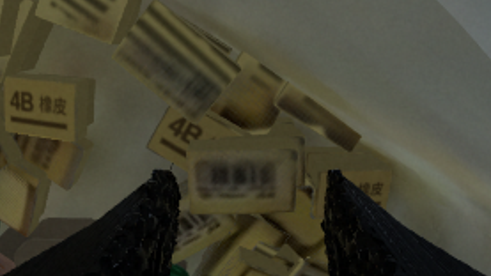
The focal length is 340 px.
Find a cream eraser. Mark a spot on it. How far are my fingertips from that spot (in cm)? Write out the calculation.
Where the fingertips would meet: pixel (250, 188), depth ≈ 9.8 cm
Cream eraser: pixel (233, 188), depth ≈ 9.6 cm
Ahead = object depth − fingertip depth = 9.6 − 9.8 = -0.2 cm
Right of the fingertips ≈ -0.5 cm
Down from the fingertips ≈ -0.1 cm
Distance = √(ahead² + right² + down²) = √((-0.2)² + (-0.5)² + (-0.1)²) = 0.5 cm
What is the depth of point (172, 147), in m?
0.108
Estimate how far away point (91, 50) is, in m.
0.119
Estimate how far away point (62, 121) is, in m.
0.102
